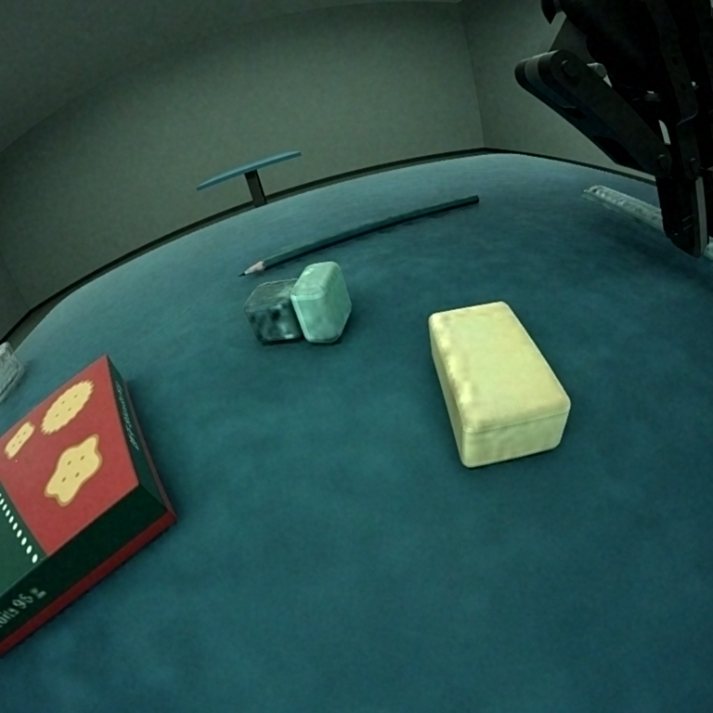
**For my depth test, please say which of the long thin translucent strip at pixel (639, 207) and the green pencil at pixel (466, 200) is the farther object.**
The green pencil

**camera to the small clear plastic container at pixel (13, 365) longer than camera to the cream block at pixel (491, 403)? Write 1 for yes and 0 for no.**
1

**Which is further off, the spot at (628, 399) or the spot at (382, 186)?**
The spot at (382, 186)

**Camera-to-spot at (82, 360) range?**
174mm

